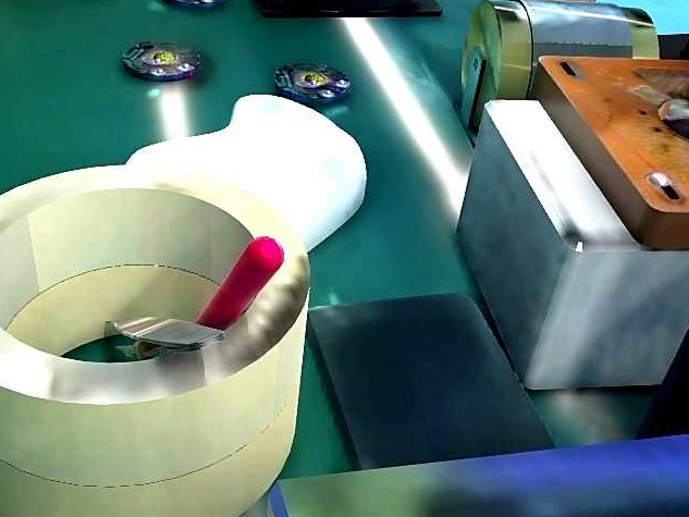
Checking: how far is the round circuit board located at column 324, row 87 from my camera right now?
43.6 centimetres
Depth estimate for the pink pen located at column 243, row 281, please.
18.5 centimetres
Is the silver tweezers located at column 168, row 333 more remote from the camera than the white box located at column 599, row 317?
no
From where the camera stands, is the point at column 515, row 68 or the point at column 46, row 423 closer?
the point at column 46, row 423
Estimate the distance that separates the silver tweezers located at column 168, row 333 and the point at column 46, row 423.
3.4 centimetres
